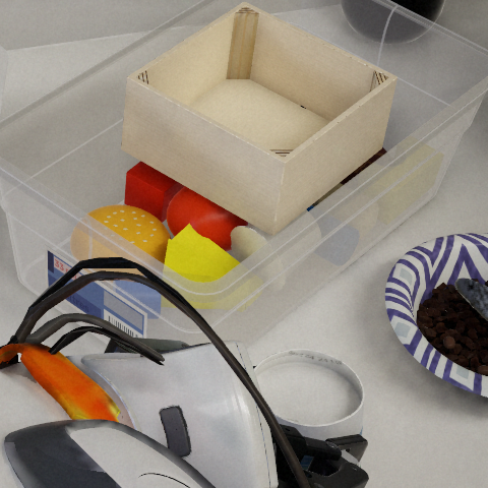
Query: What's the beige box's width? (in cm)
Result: 15.5 cm
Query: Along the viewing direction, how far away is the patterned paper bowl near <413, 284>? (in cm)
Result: 104.7 cm
